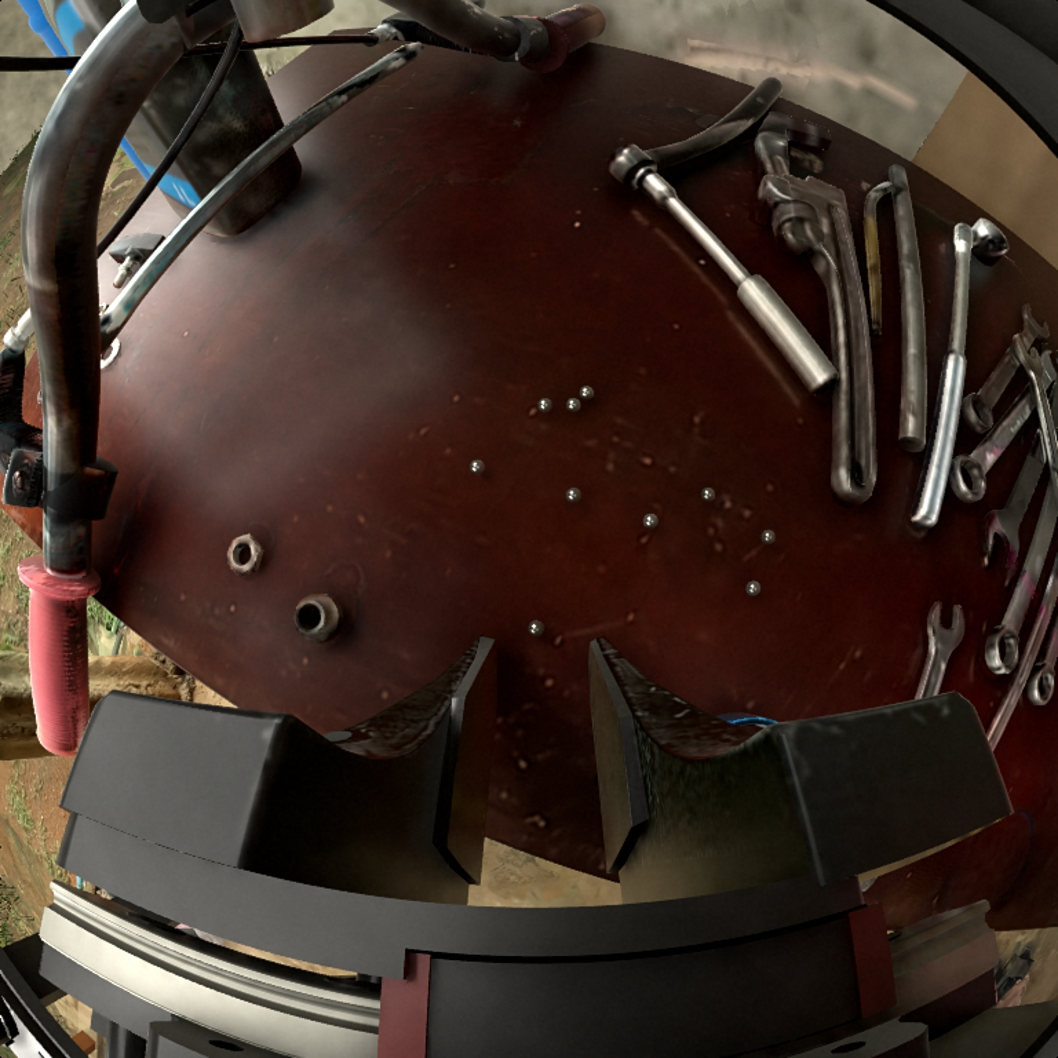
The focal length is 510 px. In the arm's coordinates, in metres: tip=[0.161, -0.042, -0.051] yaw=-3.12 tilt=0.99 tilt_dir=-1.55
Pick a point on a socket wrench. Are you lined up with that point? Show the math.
Socket wrench: pixel (628, 157)
Going straight down, the gripper lands at: (540, 635)
Error right in the picture ≈ 0.040 m
Error up in the picture ≈ 0.190 m
Picture right, in the arm's axes = (cos(yaw), sin(yaw)) = (cos(-3.12), sin(-3.12)) = (-1.000, -0.022)
Picture up, in the arm's axes = (-sin(yaw), cos(yaw)) = (0.022, -1.000)
Move = error right * picture right + error up * picture up = 0.040 * (-1.000, -0.022) + 0.190 * (0.022, -1.000) = (-0.036, -0.191) m
Goal = tip + move = (0.161, -0.042) + (-0.036, -0.191) = (0.125, -0.233) m
Length of the move = sqrt((-0.036)^2 + (-0.191)^2) = 0.194 m
Lined up (within 0.02 m)? 0.194 >= 0.02, so no
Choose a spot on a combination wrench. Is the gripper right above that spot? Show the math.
Combination wrench: pixel (992, 391)
Going straight down, the gripper lands at: (540, 635)
Error right in the picture ≈ 0.213 m
Error up in the picture ≈ 0.094 m
Picture right, in the arm's axes = (cos(yaw), sin(yaw)) = (cos(-3.12), sin(-3.12)) = (-1.000, -0.022)
Picture up, in the arm's axes = (-sin(yaw), cos(yaw)) = (0.022, -1.000)
Move = error right * picture right + error up * picture up = 0.213 * (-1.000, -0.022) + 0.094 * (0.022, -1.000) = (-0.211, -0.099) m
Goal = tip + move = (0.161, -0.042) + (-0.211, -0.099) = (-0.050, -0.141) m
Length of the move = sqrt((-0.211)^2 + (-0.099)^2) = 0.233 m
Lined up (within 0.02 m)? 0.233 >= 0.02, so no
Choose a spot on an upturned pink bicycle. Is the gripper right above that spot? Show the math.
Upturned pink bicycle: pixel (58, 230)
Going straight down, the gripper lands at: (540, 635)
Error right in the picture ≈ -0.108 m
Error up in the picture ≈ 0.079 m
Picture right, in the arm's axes = (cos(yaw), sin(yaw)) = (cos(-3.12), sin(-3.12)) = (-1.000, -0.022)
Picture up, in the arm's axes = (-sin(yaw), cos(yaw)) = (0.022, -1.000)
Move = error right * picture right + error up * picture up = -0.108 * (-1.000, -0.022) + 0.079 * (0.022, -1.000) = (0.110, -0.077) m
Goal = tip + move = (0.161, -0.042) + (0.110, -0.077) = (0.271, -0.119) m
Length of the move = sqrt(0.110^2 + (-0.077)^2) = 0.134 m
Lined up (within 0.02 m)? 0.134 >= 0.02, so no
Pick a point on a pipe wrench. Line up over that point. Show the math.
Pipe wrench: pixel (788, 210)
Going straight down, the gripper lands at: (540, 635)
Error right in the picture ≈ 0.109 m
Error up in the picture ≈ 0.168 m
Picture right, in the arm's axes = (cos(yaw), sin(yaw)) = (cos(-3.12), sin(-3.12)) = (-1.000, -0.022)
Picture up, in the arm's axes = (-sin(yaw), cos(yaw)) = (0.022, -1.000)
Move = error right * picture right + error up * picture up = 0.109 * (-1.000, -0.022) + 0.168 * (0.022, -1.000) = (-0.105, -0.170) m
Goal = tip + move = (0.161, -0.042) + (-0.105, -0.170) = (0.056, -0.212) m
Length of the move = sqrt((-0.105)^2 + (-0.170)^2) = 0.200 m
Lined up to begin with (within 0.02 m)? 0.200 >= 0.02, so no
